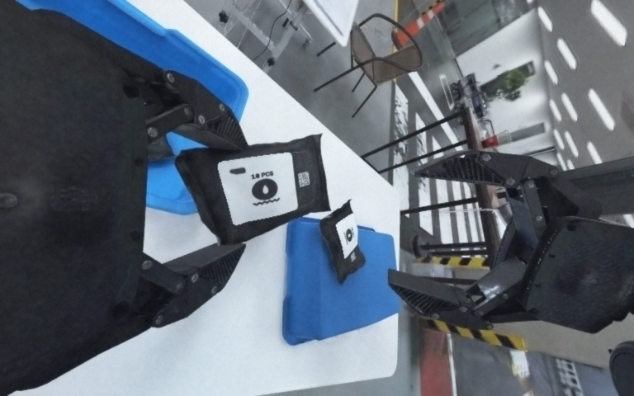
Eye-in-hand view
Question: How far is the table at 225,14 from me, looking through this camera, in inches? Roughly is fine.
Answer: 37

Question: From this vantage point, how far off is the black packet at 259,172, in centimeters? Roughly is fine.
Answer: 16

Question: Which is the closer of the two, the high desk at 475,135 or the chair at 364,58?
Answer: high desk

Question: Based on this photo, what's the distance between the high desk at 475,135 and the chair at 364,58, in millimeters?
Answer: 1075

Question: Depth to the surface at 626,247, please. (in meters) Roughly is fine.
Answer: 0.12

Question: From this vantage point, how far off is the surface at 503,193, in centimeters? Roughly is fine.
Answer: 142

